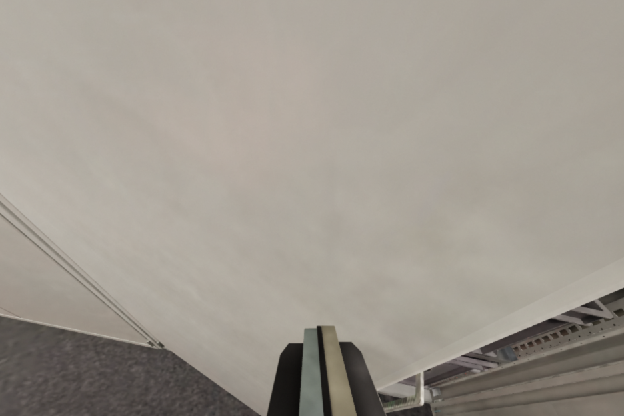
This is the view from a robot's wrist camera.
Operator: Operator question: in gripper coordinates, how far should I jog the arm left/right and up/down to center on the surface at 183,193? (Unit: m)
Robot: 0.060 meters left, 0.058 meters up
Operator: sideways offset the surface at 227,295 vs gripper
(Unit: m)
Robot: 0.062 meters left
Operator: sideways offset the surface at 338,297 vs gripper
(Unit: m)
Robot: 0.008 meters right
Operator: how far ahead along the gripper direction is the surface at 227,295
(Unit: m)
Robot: 0.071 meters
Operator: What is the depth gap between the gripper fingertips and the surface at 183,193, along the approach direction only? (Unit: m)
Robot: 0.019 meters
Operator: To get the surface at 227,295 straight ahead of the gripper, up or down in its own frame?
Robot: down
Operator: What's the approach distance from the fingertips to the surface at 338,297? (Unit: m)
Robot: 0.014 meters
